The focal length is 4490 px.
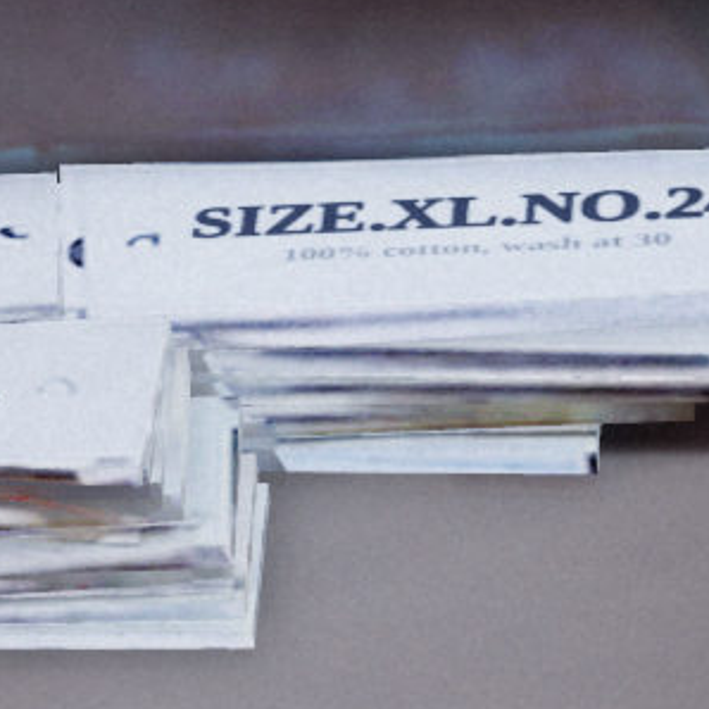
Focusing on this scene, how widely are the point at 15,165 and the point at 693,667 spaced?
0.462 feet

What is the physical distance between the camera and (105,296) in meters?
0.728

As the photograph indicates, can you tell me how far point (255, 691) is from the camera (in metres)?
0.717

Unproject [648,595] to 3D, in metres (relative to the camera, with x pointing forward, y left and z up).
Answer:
(0.724, -0.047, -0.039)

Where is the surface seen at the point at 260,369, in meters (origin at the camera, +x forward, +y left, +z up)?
(0.735, 0.015, -0.003)

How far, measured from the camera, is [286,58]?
730mm

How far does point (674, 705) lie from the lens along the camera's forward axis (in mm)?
708

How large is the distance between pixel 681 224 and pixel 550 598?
6.5cm

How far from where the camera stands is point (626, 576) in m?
0.727

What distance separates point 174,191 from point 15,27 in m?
0.040

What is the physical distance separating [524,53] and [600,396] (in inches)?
2.26

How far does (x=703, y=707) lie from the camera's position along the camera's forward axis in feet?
2.320

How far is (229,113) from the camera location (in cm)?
73.9

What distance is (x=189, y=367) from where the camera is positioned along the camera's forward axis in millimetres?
733

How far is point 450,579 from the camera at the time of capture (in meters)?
0.729

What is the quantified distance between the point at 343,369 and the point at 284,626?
4.3cm

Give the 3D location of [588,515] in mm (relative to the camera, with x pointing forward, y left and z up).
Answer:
(736, -38, -26)
